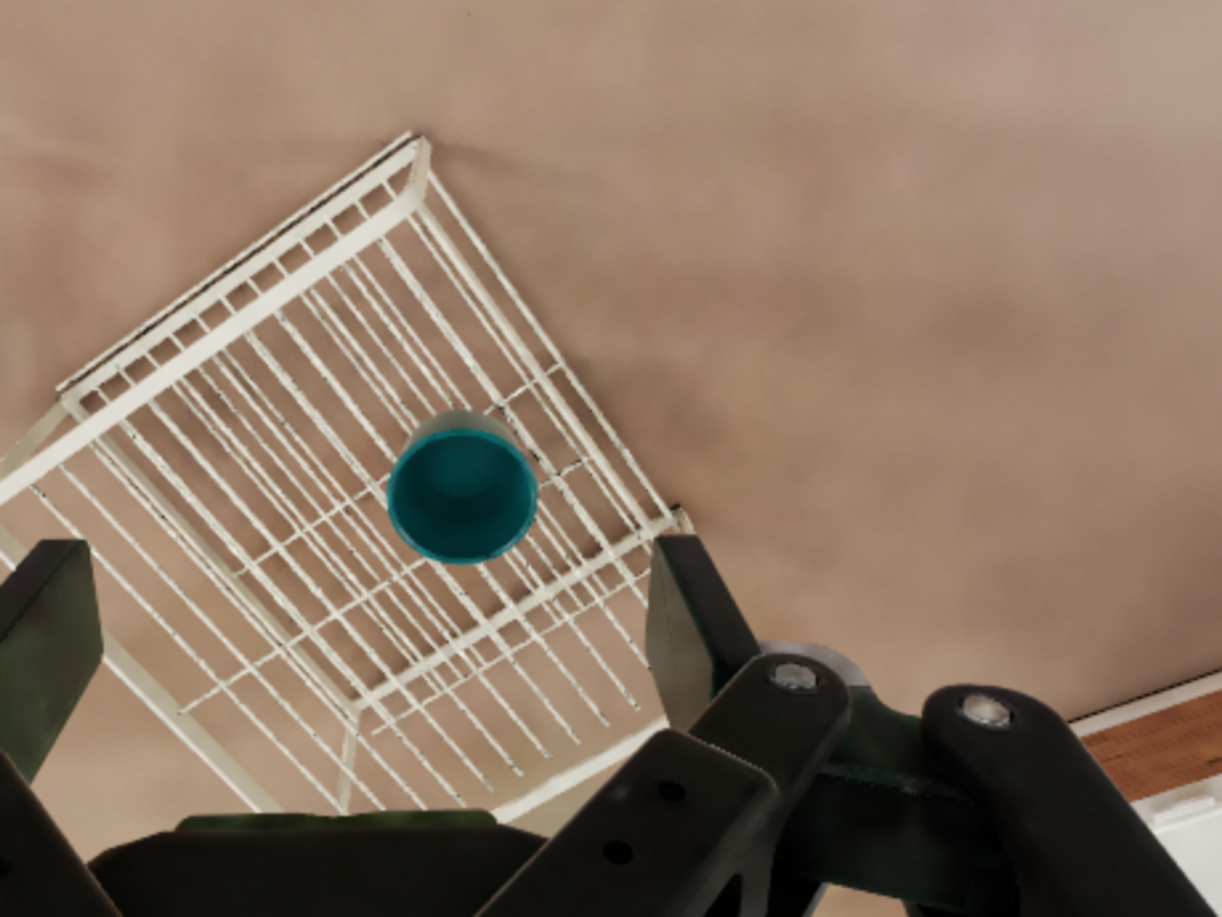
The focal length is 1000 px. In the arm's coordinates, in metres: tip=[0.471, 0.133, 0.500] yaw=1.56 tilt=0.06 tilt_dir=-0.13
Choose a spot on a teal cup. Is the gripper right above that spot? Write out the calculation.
Teal cup: at (466, 485)
Where the gripper would land: (428, 171)
Gap right in the picture ≈ 0.018 m
Gap up in the picture ≈ -0.125 m
Picture right, in the arm's axes = (cos(yaw), sin(yaw)) = (cos(1.56), sin(1.56)) = (0.011, 1.000)
Picture up, in the arm's axes = (-sin(yaw), cos(yaw)) = (-1.000, 0.011)
Move = gap right × picture right + gap up × picture up = 0.018 × (0.011, 1.000) + (-0.125) × (-1.000, 0.011) = (0.125, 0.017) m
Goal = tip + move = (0.471, 0.133) + (0.125, 0.017) = (0.596, 0.150) m
Length of the move = √(0.125² + 0.017²) = 0.126 m
Lined up (within 0.02 m)? 0.126 ≥ 0.02, so no
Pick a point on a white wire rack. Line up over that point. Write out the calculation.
White wire rack: at (338, 253)
Where the gripper would land: (428, 171)
Gap right in the picture ≈ -0.034 m
Gap up in the picture ≈ -0.009 m
Picture right, in the arm's axes = (cos(yaw), sin(yaw)) = (cos(1.56), sin(1.56)) = (0.011, 1.000)
Picture up, in the arm's axes = (-sin(yaw), cos(yaw)) = (-1.000, 0.011)
Move = gap right × picture right + gap up × picture up = -0.034 × (0.011, 1.000) + (-0.009) × (-1.000, 0.011) = (0.009, -0.034) m
Goal = tip + move = (0.471, 0.133) + (0.009, -0.034) = (0.480, 0.099) m
Length of the move = √(0.009² + (-0.034)²) = 0.035 m
Already lined up (within 0.02 m)? 0.035 ≥ 0.02, so no
